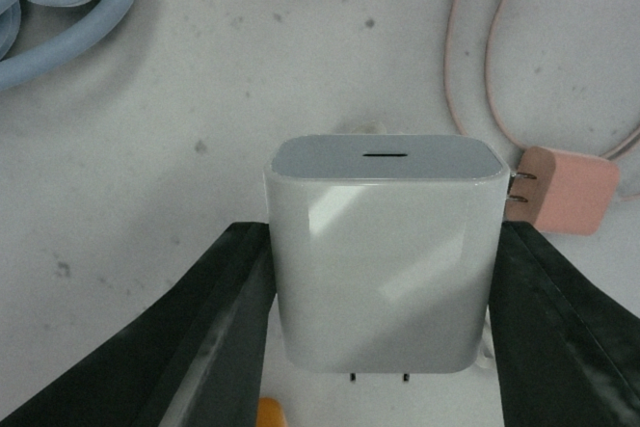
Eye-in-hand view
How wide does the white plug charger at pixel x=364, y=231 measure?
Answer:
About 4.0 cm across.
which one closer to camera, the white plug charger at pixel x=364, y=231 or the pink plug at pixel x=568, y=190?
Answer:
Going with the white plug charger.
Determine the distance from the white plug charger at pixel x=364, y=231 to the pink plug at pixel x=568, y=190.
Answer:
I'd say 18.0 cm.
